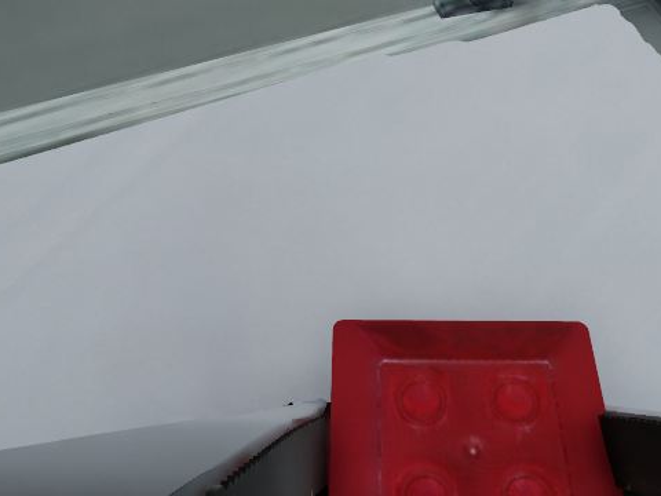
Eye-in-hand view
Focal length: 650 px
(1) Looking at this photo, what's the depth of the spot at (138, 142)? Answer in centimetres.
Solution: 15.4 cm
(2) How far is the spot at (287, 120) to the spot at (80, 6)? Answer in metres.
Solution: 1.110 m
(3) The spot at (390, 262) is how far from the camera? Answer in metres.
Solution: 0.134 m
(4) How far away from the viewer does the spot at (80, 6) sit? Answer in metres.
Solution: 1.116 m
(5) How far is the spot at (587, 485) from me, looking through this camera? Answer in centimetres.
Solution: 6.9 cm
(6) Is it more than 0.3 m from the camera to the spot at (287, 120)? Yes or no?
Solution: No
